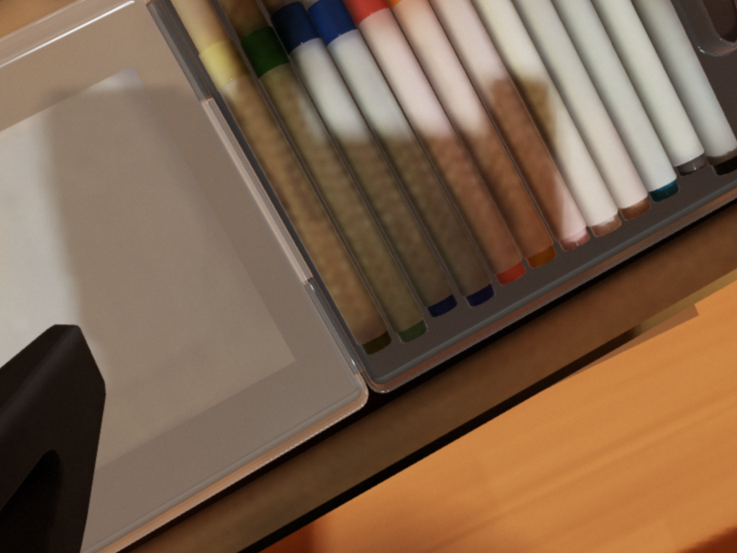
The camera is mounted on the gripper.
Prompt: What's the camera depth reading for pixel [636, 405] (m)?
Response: ~0.73 meters.

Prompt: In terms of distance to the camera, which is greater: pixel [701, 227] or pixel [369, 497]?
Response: Pixel [369, 497].

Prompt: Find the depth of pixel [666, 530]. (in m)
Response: ~0.74 meters.

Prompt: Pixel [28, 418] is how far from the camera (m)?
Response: ~0.09 meters.

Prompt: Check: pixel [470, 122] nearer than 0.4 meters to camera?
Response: Yes.

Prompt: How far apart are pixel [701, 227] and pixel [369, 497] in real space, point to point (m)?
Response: ~0.53 meters.

